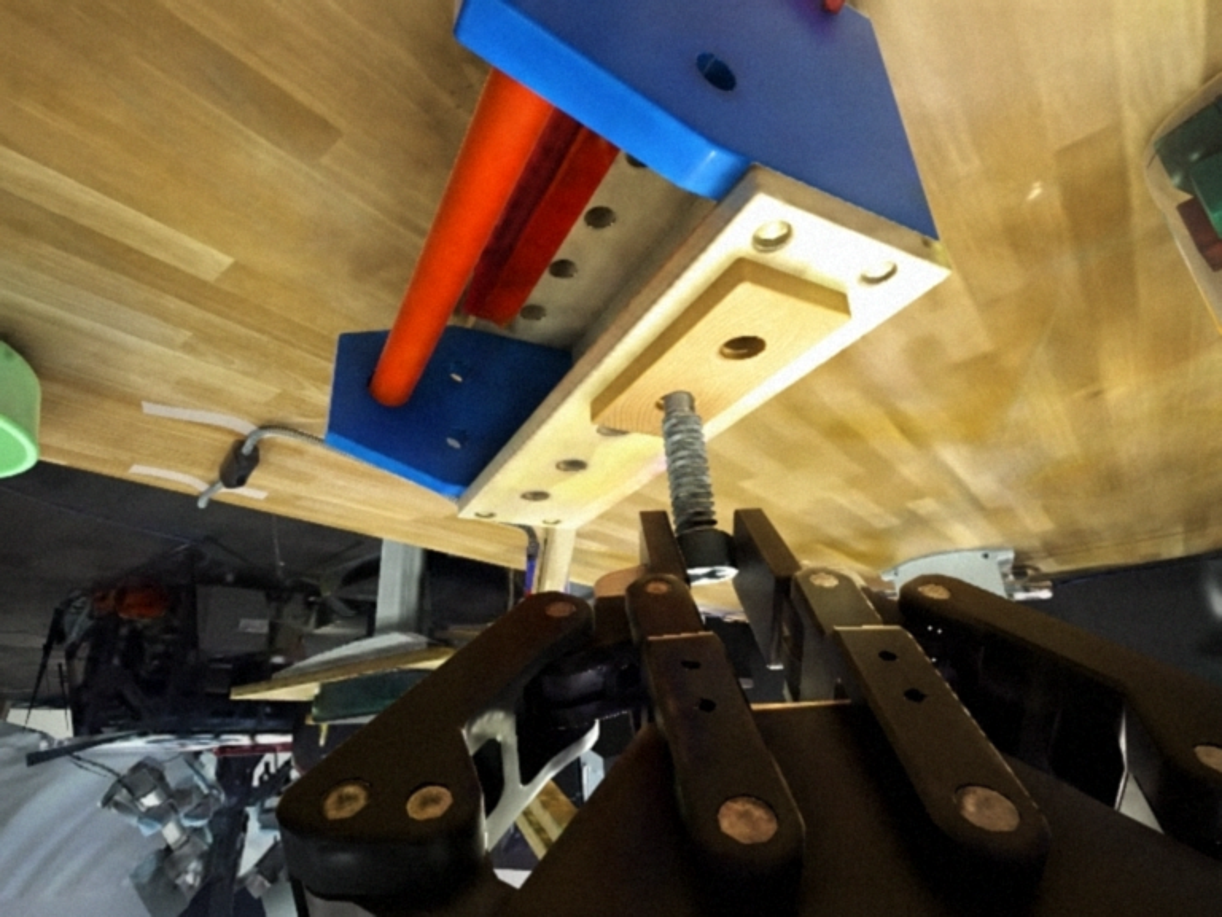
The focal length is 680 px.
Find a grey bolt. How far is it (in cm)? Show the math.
Position in the image: (684, 438)
Edges: (666, 395), (716, 580)
Apparent size = sqrt((716 - 666)^2 + (580 - 395)^2) = 192 px
True size ≈ 5.1 cm
Depth = focal length * true size / apparent size = 680 * 5.1 / 192 = 18.1 cm
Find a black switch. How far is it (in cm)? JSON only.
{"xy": [229, 468], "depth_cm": 53.5}
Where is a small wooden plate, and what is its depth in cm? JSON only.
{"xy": [756, 314], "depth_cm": 18.6}
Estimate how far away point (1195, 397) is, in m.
0.55
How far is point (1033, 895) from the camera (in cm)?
6.8
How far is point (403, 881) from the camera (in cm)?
7.6
